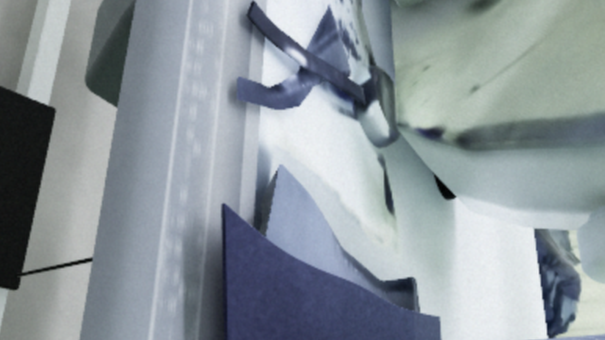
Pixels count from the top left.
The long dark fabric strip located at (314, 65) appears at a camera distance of 0.28 meters.
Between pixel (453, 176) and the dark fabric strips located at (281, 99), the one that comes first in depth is the dark fabric strips located at (281, 99).
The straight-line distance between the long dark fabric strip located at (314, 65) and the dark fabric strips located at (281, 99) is 0.03 meters.
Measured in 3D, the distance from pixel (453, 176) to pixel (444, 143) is 0.05 meters.
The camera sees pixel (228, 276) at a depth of 0.19 meters.
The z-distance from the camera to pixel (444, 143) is 0.33 meters.
